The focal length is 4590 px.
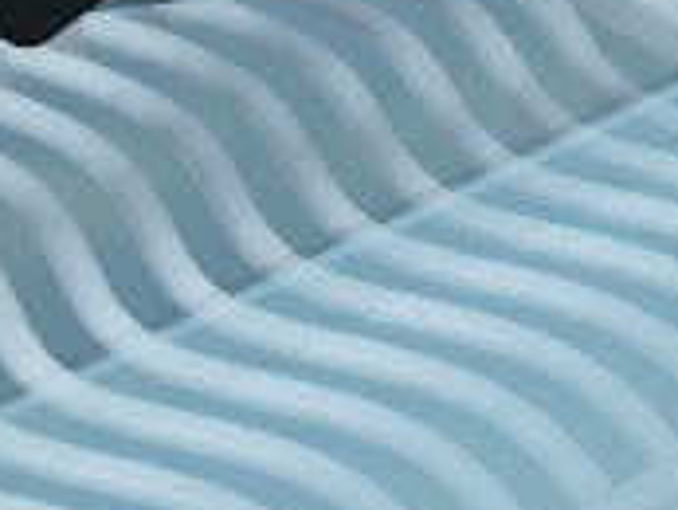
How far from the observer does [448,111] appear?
1.402 feet

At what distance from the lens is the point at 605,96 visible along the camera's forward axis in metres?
0.43

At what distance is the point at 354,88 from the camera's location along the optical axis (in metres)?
0.43

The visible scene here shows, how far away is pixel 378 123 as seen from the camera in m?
0.42

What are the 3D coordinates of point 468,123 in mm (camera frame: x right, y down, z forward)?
(12, -12, 426)

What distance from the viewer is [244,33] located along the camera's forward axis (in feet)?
1.43

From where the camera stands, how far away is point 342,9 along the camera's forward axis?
1.448 ft

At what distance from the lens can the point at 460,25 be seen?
0.44m

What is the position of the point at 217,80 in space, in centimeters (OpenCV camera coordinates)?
(-1.1, -1.6, 42.8)

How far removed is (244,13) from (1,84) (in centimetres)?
2.6

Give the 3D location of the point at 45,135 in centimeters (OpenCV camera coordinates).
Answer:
(-2.7, -1.1, 41.6)

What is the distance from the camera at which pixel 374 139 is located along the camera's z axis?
0.42 metres

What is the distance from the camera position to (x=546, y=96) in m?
0.43
